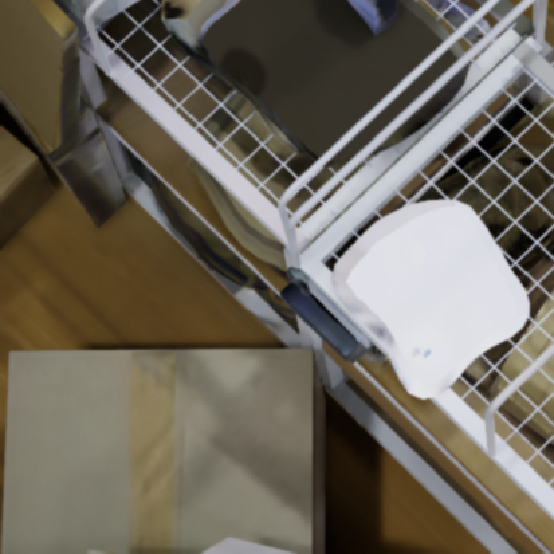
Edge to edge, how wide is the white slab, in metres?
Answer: 0.20 metres
